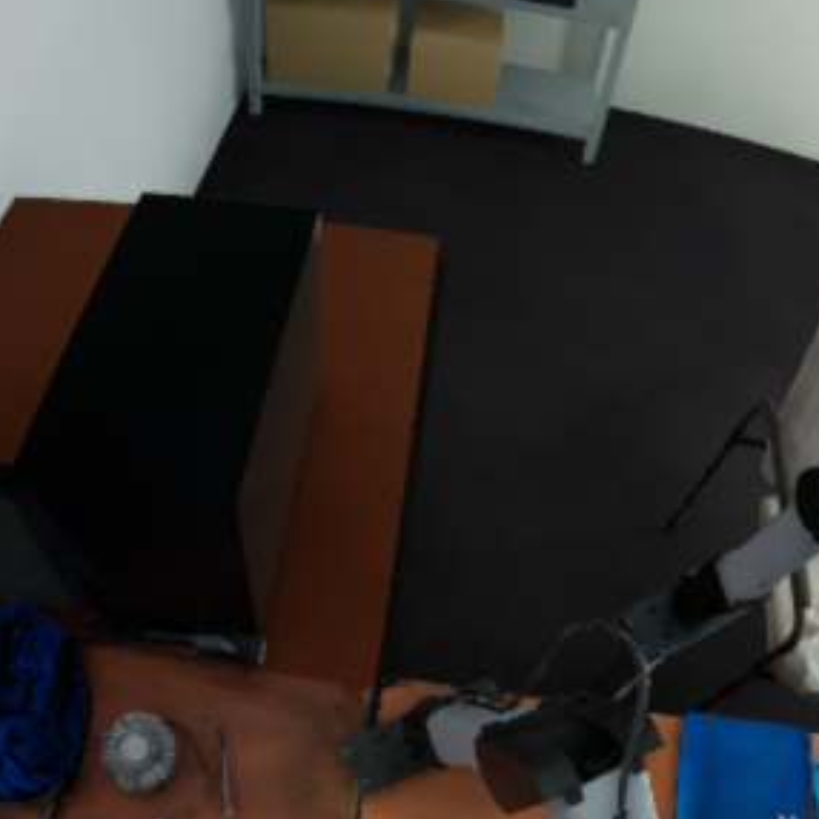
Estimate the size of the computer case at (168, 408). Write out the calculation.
True size ≈ 53.6 cm
Edges: (121, 644), (211, 197)
Size in the image = sqrt((211 - 121)^2 + (644 - 197)^2) = 456 px
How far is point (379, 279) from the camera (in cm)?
130.7
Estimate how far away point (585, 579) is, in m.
1.89
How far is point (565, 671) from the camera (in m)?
1.77
